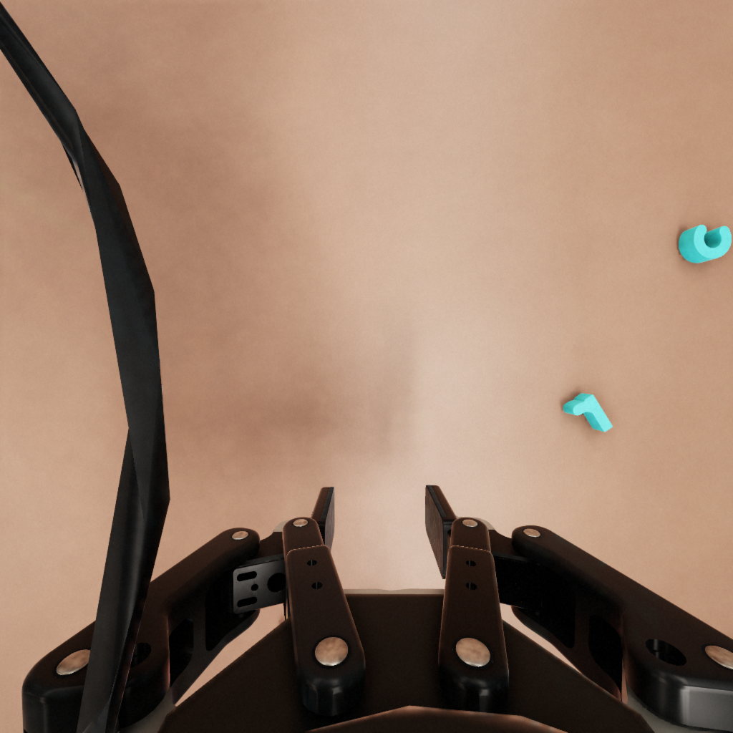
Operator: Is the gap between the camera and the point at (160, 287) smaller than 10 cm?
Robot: no
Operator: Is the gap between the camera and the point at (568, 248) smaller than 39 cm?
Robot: yes
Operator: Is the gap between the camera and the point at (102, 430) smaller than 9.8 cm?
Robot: no
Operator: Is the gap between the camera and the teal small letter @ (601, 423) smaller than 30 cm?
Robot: yes
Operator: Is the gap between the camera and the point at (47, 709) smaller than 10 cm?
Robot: yes
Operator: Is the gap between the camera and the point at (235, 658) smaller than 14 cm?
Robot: no
